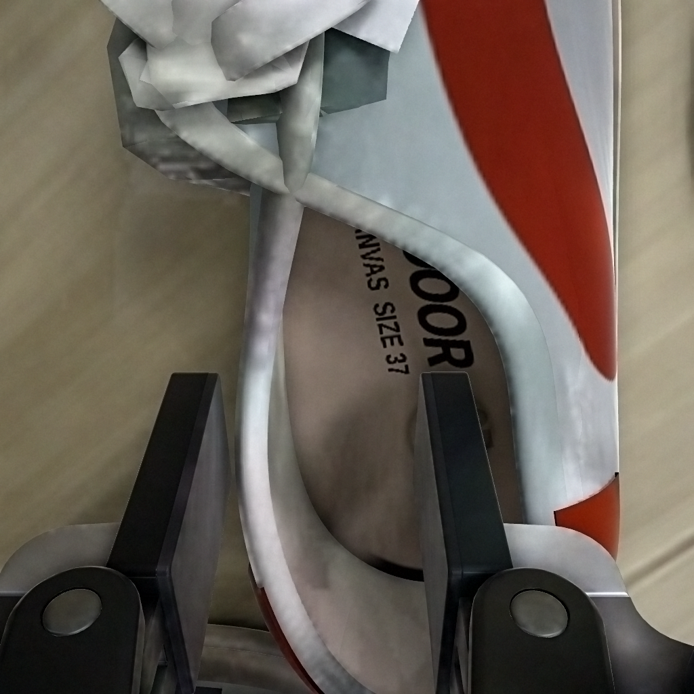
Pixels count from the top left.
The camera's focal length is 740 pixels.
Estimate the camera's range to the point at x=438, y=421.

approximately 9.5 cm

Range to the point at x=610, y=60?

approximately 12.5 cm

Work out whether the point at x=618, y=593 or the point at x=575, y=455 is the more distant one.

the point at x=575, y=455

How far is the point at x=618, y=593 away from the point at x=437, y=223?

approximately 5.0 cm

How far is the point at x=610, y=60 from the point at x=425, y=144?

approximately 5.1 cm

